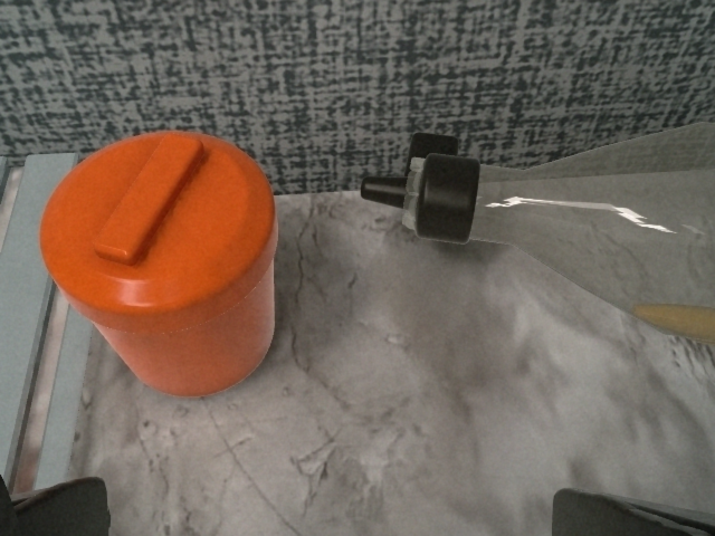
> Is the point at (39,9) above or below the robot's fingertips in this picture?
above
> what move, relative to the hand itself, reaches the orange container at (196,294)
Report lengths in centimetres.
3.7 to the left, then 0.2 up, then 6.1 forward
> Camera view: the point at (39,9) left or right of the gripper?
left
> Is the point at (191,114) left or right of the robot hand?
left
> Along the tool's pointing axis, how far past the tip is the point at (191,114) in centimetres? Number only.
19.9
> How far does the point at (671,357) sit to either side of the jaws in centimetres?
11.3 to the right
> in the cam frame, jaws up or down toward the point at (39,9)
up
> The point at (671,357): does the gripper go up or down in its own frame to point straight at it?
down
